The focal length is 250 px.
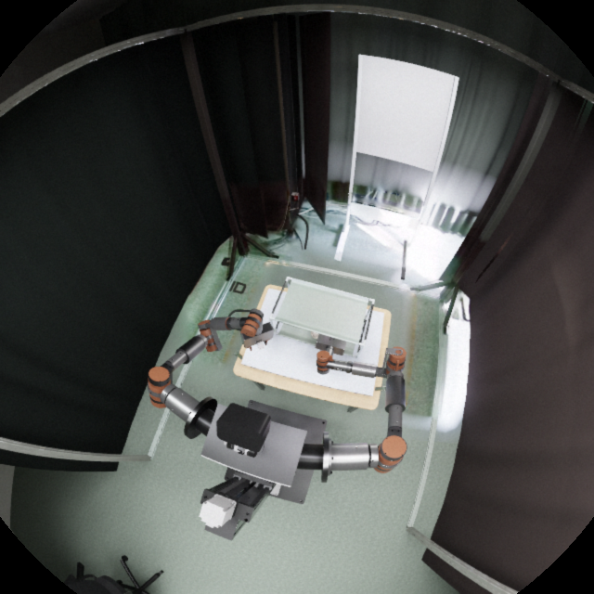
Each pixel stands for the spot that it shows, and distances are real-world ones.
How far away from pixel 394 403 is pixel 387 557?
5.143 feet

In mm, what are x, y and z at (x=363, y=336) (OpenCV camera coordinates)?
(370, 220, 1376)

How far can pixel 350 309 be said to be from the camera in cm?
125.8

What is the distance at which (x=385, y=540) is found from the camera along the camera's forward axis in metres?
1.133

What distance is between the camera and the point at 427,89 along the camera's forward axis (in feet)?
3.871

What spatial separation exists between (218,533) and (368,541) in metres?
1.477

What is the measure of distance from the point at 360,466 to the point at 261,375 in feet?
2.523

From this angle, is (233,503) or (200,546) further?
(200,546)

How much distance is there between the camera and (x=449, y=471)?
1.359 metres

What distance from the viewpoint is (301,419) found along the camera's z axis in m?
1.328

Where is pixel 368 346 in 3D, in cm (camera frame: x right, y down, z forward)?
(39.5, 27.3, 134.3)

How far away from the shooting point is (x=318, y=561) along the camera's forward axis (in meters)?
1.084

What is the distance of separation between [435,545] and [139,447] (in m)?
2.196

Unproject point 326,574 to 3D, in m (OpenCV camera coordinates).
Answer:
(0.206, 1.962, 1.010)

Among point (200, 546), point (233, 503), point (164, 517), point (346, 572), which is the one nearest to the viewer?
point (233, 503)

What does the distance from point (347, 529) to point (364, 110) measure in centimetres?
303.4

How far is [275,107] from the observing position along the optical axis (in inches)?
59.84

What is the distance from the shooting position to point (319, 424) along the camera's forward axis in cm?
131.0

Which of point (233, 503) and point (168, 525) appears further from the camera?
point (168, 525)

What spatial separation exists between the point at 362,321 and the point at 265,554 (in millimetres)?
1775

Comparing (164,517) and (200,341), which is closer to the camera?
(200,341)

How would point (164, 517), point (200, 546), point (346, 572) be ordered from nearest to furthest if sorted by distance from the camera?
point (346, 572), point (200, 546), point (164, 517)

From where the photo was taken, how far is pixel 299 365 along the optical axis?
130.9cm
